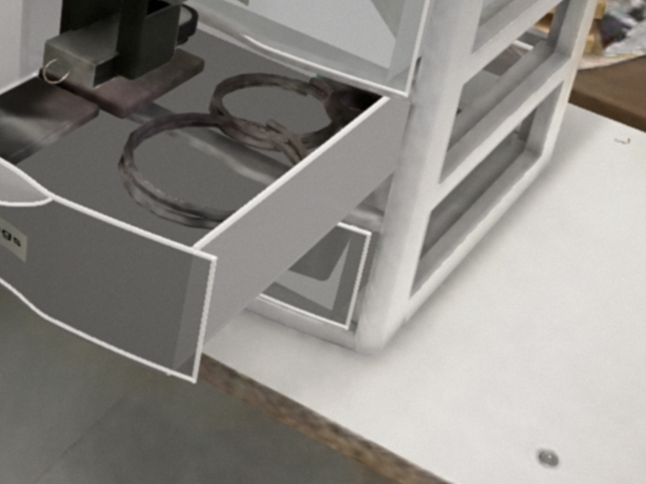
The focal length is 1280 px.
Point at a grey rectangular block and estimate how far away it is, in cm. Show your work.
Location: (74, 48)
Edges: (44, 49), (115, 51)
Span in the image = √((115 − 44)² + (51 − 49)²) = 71 px
Physical span ≈ 2.0 cm
Distance from the camera = focal length × physical span / span in the image = 1280 × 2.0 / 71 = 36.1 cm
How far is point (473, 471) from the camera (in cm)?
43.9
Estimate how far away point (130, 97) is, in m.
0.479
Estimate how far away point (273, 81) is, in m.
0.510
